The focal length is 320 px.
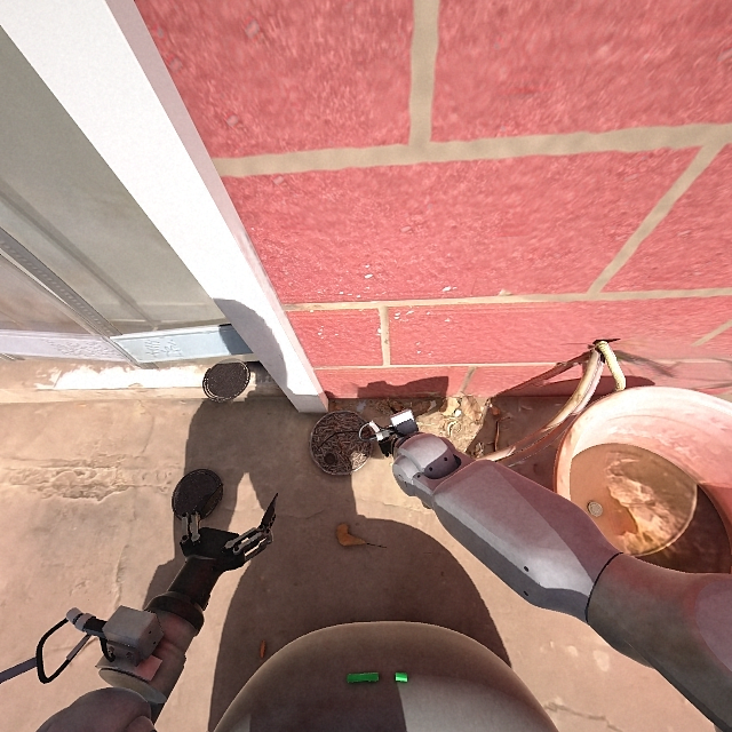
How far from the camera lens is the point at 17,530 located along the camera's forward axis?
774 millimetres

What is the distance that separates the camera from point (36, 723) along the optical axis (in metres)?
0.610

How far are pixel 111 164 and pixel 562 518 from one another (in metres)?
0.539

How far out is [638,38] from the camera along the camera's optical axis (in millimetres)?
227

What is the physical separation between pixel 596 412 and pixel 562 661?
1.553 ft

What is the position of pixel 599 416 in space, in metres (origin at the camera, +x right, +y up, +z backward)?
(0.465, -0.101, -0.627)

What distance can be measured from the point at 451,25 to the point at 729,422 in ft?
2.685

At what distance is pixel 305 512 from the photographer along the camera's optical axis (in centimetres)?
74.0

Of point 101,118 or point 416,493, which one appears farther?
point 416,493

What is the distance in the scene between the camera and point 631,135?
28.1 centimetres

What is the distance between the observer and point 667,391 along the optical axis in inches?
24.16

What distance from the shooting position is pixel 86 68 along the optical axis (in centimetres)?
22.3

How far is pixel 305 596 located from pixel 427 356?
0.568 m

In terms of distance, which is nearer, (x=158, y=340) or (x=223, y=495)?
(x=158, y=340)

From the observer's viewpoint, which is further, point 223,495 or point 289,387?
point 223,495

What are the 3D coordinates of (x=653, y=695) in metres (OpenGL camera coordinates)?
(0.514, -0.590, -0.564)

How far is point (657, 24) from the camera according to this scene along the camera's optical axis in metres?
0.220
